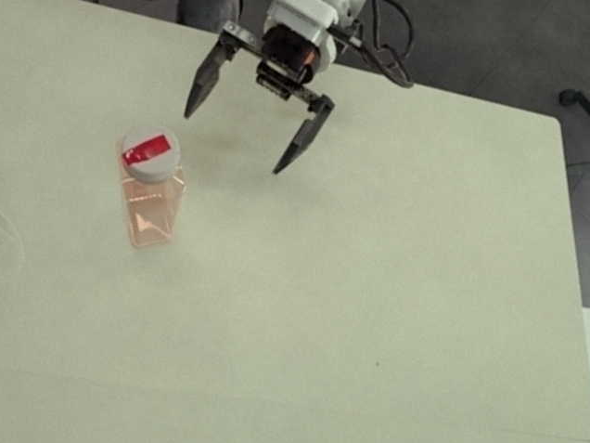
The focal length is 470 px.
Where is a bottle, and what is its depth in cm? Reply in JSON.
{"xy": [161, 211], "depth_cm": 35.7}
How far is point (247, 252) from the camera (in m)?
0.48
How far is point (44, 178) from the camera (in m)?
0.46
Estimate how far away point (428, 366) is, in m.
0.48
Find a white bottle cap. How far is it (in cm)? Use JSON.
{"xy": [138, 153], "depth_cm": 31.0}
